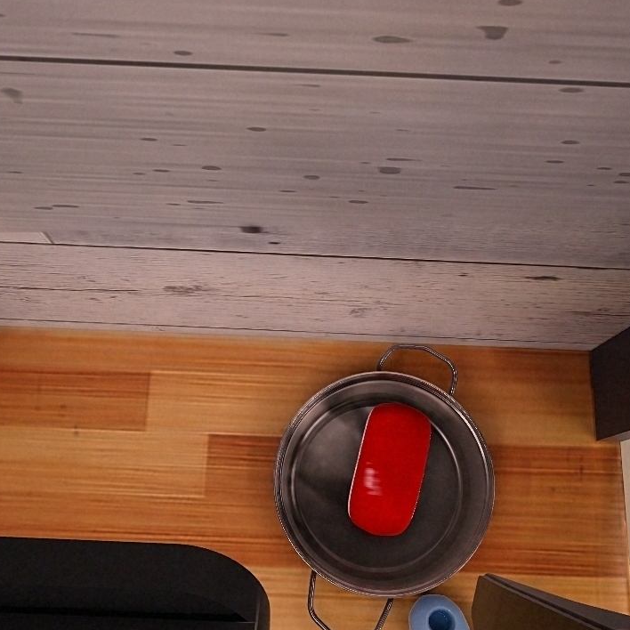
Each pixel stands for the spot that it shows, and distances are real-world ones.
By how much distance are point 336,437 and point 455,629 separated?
0.10m

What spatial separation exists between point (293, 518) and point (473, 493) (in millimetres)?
86

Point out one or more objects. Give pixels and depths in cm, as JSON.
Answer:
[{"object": "metal pot", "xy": [328, 542], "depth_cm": 35.9}, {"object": "blue handled scoop", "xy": [429, 622], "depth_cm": 34.2}]

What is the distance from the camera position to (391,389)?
367 millimetres

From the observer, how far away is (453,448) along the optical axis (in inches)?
14.62

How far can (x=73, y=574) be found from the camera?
3.7 cm

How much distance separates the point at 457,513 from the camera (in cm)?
36.3

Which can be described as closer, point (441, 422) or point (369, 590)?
point (369, 590)

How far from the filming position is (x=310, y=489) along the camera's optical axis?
365mm

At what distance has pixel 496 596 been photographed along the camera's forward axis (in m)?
0.14

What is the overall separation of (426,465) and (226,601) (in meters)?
0.34

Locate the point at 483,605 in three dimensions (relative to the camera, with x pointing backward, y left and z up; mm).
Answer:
(-147, -33, -57)

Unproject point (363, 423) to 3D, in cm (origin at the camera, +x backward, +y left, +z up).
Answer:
(-37.5, -2.4, -5.4)

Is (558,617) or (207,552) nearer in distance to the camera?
(207,552)

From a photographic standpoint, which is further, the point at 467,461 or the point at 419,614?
the point at 467,461

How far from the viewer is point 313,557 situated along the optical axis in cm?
33.6

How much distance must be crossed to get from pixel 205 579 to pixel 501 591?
0.364ft

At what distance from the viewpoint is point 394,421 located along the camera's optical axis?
0.35m
